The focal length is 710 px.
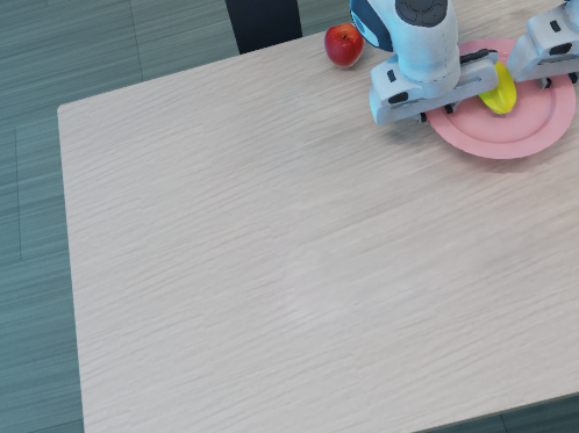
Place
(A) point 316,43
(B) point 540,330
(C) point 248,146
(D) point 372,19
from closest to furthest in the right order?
(D) point 372,19 → (B) point 540,330 → (C) point 248,146 → (A) point 316,43

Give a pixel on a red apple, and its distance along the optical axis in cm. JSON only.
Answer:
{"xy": [341, 49], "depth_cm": 130.0}

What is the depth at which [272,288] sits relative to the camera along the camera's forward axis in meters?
1.176

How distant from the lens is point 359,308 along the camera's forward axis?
1144 mm

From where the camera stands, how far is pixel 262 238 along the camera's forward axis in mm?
1220

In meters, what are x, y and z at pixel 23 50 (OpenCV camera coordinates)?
(-0.931, -0.583, 2.419)

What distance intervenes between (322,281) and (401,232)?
15.5 centimetres

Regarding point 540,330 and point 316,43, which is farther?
point 316,43

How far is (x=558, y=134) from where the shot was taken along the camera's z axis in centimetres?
117.1

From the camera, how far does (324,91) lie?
1.345 m

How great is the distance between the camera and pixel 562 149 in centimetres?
123.0

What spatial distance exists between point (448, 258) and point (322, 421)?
32.8cm

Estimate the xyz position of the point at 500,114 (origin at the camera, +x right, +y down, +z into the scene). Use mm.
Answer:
(351, -171, 1209)

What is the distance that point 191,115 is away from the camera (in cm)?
135.8

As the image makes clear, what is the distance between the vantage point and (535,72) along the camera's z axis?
114.9cm

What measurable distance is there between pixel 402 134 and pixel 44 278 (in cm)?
120.0

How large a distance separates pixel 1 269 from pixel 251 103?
42.92 inches
